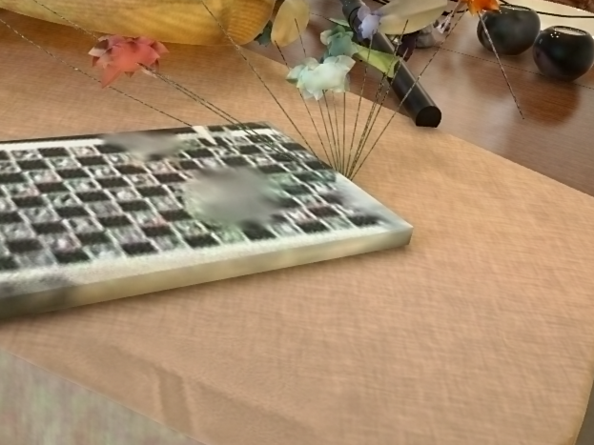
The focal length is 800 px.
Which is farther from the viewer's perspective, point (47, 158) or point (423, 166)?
point (423, 166)

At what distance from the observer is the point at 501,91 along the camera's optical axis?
944 mm

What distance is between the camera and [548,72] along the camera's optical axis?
101.8 cm

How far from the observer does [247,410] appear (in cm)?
37.3

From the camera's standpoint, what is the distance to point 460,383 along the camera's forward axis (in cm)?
42.3

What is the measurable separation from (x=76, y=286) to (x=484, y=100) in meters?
0.602

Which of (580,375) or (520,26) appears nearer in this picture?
(580,375)

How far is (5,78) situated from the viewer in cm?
70.8

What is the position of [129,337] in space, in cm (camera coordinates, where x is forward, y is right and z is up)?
(40.7, -8.7, -6.0)

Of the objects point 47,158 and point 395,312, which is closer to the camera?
point 395,312

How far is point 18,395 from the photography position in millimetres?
389

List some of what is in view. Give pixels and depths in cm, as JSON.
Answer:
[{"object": "chequered board", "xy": [255, 203], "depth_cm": 53.8}, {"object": "artificial flowers", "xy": [386, 19], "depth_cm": 71.1}]

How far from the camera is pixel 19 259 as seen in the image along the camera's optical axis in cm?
42.8

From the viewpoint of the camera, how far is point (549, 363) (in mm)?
455

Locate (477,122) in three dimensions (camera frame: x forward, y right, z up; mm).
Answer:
(828, 179, 98)

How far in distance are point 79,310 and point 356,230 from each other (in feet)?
0.632

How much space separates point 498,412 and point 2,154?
35.8 cm

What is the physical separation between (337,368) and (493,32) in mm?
763
